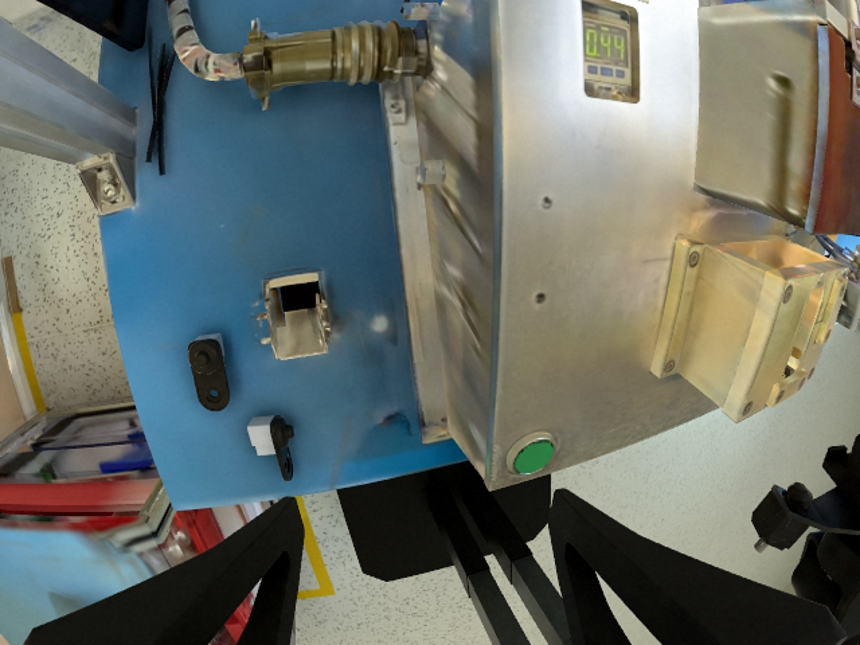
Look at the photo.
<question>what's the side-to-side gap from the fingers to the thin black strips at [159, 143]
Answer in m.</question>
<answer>left: 0.188</answer>
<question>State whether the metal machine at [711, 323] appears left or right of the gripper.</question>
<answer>right</answer>
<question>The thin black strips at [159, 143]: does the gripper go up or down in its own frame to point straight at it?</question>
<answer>up</answer>
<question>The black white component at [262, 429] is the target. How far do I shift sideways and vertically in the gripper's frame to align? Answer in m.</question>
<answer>left: 0.116; down: 0.083</answer>
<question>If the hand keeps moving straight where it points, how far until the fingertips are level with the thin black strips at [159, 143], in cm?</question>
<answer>18.9</answer>
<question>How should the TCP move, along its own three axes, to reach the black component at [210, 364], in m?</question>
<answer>left: 0.143; down: 0.029; forward: 0.155</answer>
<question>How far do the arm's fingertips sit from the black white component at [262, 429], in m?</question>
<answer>0.217</answer>
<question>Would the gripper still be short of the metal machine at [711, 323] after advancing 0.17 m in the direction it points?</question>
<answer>No</answer>
